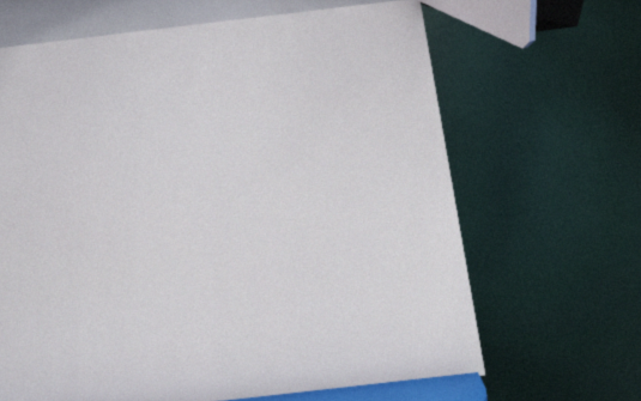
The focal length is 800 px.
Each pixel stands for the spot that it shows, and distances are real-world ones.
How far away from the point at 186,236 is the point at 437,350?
5.4 centimetres

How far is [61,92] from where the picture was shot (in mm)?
172

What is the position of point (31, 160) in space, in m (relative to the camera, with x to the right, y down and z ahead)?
(-0.061, -0.008, 0.168)

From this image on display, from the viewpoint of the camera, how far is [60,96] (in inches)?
6.76

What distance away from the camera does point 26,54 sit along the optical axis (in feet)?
0.573

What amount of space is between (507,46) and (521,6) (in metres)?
0.270

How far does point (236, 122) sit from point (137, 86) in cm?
2.4

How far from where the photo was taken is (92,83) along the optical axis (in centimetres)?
17.2

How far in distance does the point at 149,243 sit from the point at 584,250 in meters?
0.262

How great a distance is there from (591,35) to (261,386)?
314mm

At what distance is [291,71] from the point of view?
171 millimetres

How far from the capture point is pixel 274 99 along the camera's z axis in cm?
16.9

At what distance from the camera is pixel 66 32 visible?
0.180 meters

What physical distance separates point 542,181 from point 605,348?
8.0 cm

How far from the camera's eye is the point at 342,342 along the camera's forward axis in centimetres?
15.5

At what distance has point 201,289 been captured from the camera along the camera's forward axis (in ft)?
0.521

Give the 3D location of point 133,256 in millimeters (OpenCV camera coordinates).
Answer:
(-38, 11, 161)

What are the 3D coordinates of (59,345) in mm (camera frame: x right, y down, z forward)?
(-51, 28, 157)
